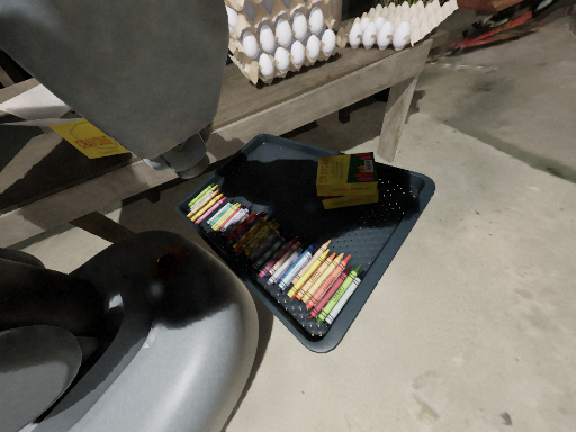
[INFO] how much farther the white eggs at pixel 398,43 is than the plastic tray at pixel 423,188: 9.1 inches
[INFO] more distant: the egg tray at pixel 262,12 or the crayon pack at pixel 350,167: the egg tray
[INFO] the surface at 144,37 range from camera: 2.9 inches
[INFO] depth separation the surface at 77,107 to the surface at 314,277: 7.0 inches
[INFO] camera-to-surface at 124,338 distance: 12.8 inches
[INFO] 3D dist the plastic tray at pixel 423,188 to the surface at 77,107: 14.4 inches
